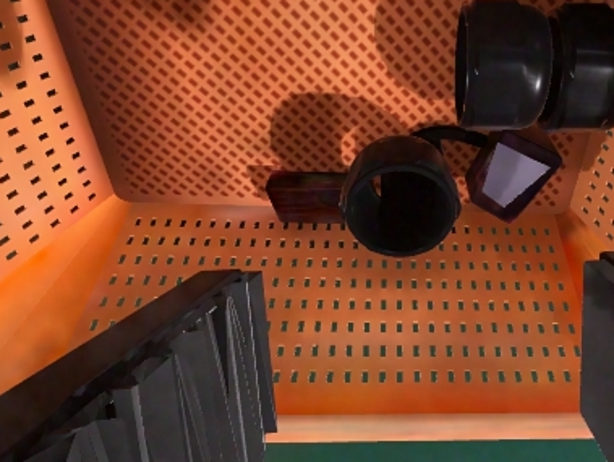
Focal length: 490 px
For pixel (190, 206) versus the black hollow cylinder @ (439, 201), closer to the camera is the black hollow cylinder @ (439, 201).
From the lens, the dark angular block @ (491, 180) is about 17cm away.
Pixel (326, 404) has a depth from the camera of 16cm.
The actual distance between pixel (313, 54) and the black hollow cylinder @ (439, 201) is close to 7cm.
